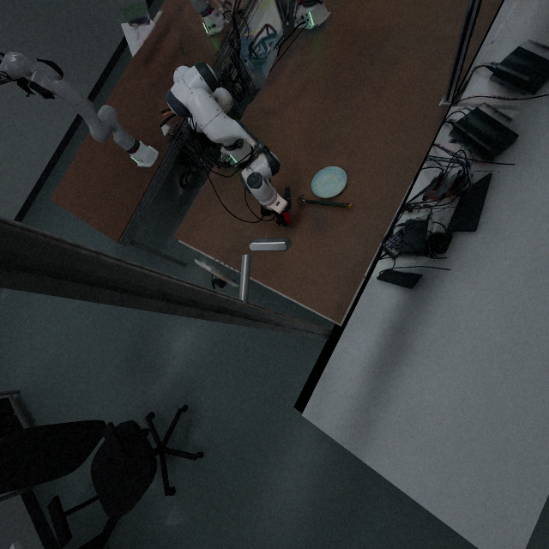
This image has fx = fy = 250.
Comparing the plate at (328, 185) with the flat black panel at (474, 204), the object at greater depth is the plate.
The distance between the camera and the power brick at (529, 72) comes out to 1.1 m.
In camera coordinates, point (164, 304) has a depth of 0.3 m.
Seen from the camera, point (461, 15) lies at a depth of 1.3 m.
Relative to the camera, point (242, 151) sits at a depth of 1.5 m.
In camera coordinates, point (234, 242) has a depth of 1.5 m.
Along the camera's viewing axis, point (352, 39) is 1.5 m out.
